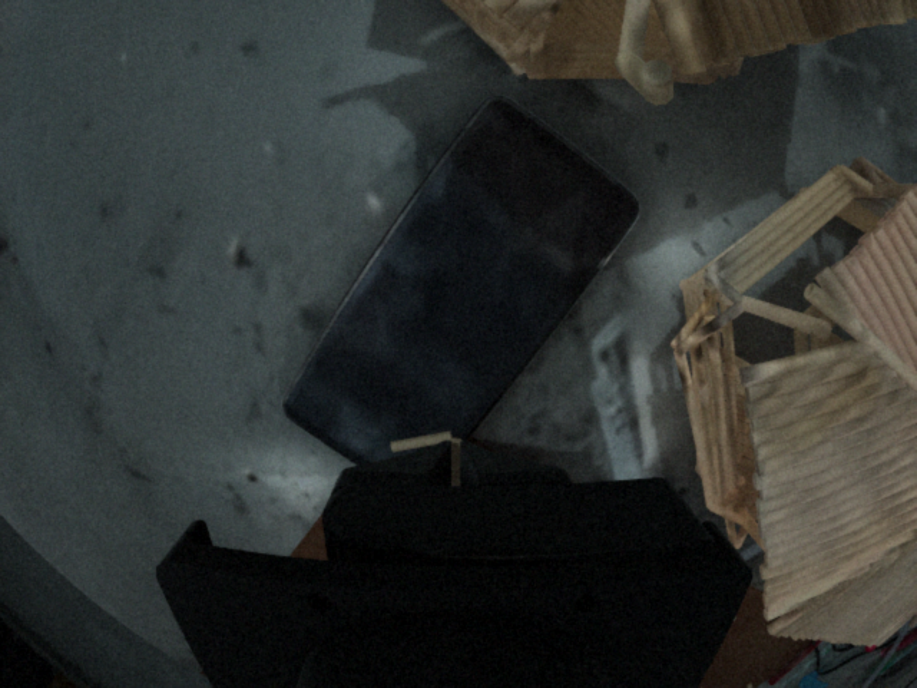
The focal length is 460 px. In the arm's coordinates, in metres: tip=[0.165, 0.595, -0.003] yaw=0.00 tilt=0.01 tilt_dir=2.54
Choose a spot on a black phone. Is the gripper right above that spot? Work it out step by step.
Black phone: at (533, 244)
Spot straight below the gripper: (457, 421)
Offset right in the picture ≈ 0.030 m
Offset up in the picture ≈ 0.076 m
Picture right, in the arm's axes = (cos(yaw), sin(yaw)) = (cos(0.00), sin(0.00)) = (1.000, 0.000)
Picture up, in the arm's axes = (-sin(yaw), cos(yaw)) = (0.000, 1.000)
Move = offset right × picture right + offset up × picture up = 0.030 × (1.000, 0.000) + 0.076 × (0.000, 1.000) = (0.030, 0.076) m
Goal = tip + move = (0.165, 0.595) + (0.030, 0.076) = (0.195, 0.671) m
Length of the move = √(0.030² + 0.076²) = 0.082 m
Lined up (within 0.02 m)? 0.082 ≥ 0.02, so no
